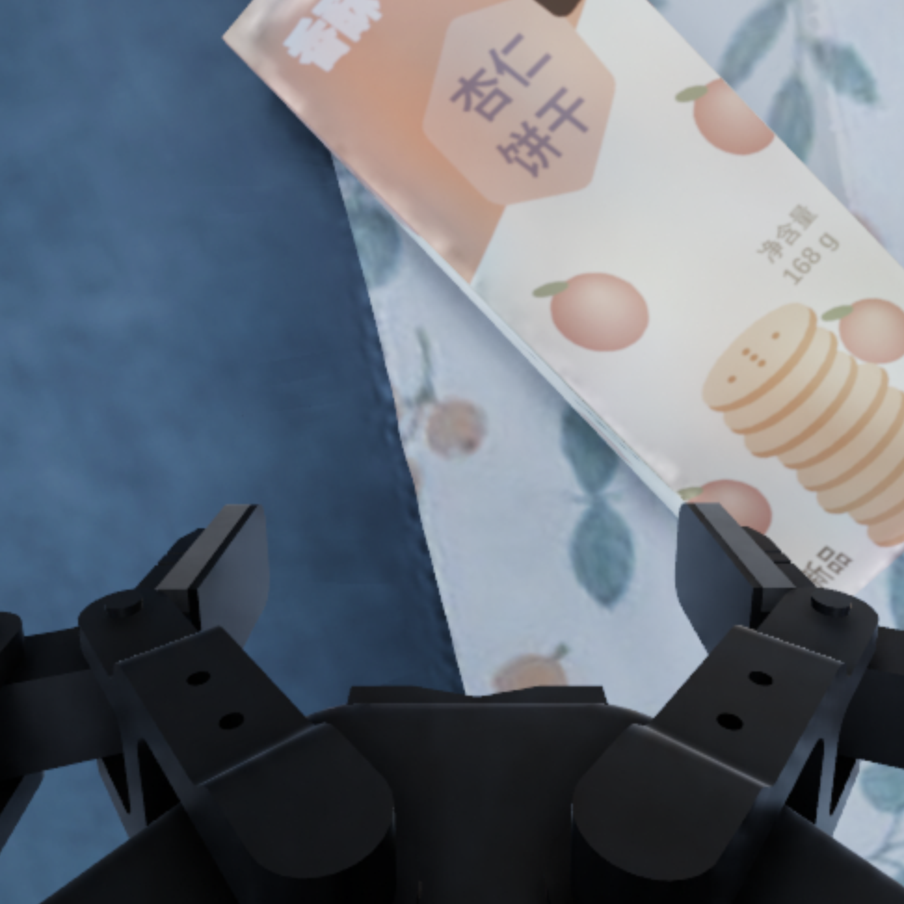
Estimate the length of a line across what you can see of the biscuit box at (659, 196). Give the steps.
Real size ≈ 9.0 cm
Edge pixels: (509, 340), (751, 109)
Size in the image = sqrt((751 - 509)^2 + (340 - 109)^2) = 335 px
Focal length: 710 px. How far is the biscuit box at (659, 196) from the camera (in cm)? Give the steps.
Depth = focal length * real size / size in the image = 710 * 9.0 / 335 = 19.1 cm
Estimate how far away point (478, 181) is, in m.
0.194
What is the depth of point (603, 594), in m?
0.258
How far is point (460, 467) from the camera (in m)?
0.256
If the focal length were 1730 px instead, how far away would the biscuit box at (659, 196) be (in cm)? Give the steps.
Depth = focal length * real size / size in the image = 1730 * 9.0 / 335 = 46.5 cm
